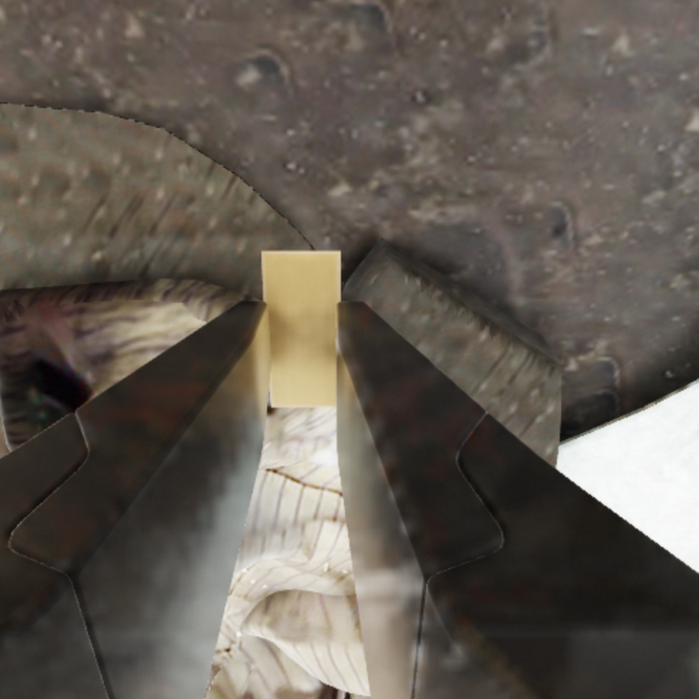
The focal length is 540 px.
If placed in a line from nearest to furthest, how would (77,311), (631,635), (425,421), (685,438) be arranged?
(631,635) < (425,421) < (77,311) < (685,438)

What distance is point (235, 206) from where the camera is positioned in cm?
15.4

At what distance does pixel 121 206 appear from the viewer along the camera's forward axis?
0.487 feet

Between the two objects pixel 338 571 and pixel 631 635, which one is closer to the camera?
pixel 631 635

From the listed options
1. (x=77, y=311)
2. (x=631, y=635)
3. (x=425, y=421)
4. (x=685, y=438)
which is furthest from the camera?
(x=685, y=438)

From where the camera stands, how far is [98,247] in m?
0.149

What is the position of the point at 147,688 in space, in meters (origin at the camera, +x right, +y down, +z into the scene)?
(-0.015, 0.025, 0.044)

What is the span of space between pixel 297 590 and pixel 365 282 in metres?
0.129

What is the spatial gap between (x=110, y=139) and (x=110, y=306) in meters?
0.046

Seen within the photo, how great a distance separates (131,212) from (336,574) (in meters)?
0.145

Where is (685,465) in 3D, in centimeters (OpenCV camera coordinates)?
(11.7, 3.9, 20.1)

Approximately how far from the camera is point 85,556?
0.108 feet

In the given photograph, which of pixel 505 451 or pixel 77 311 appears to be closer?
pixel 505 451

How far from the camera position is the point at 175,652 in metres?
0.049

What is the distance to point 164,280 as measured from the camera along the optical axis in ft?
0.499

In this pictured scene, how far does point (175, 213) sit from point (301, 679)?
0.581 ft

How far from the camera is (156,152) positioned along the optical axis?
0.144m

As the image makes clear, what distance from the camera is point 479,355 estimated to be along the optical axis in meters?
0.165

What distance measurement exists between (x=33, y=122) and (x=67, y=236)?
3.2cm

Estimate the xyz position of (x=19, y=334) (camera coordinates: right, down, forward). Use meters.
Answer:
(-0.090, -0.005, 0.146)

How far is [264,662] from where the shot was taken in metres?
0.225

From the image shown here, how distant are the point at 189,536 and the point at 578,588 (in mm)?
32

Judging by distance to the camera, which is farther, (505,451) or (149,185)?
(149,185)
